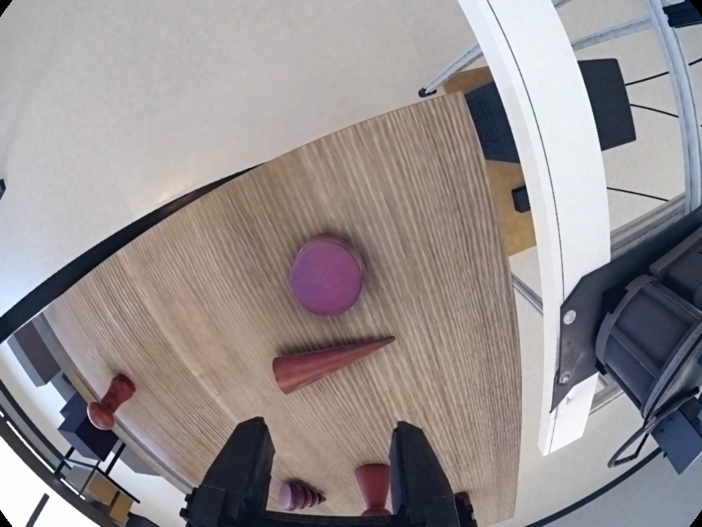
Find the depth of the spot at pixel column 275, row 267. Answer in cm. 16.2
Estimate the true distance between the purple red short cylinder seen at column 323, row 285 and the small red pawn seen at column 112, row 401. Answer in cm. 22.3
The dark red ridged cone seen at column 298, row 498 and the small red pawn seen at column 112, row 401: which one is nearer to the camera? small red pawn
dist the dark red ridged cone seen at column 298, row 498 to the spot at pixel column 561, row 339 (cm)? 28.2
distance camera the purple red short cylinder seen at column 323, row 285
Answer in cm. 14.6
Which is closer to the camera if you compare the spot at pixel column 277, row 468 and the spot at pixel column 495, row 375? spot at pixel column 495, row 375
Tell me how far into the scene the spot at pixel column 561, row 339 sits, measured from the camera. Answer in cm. 18.5
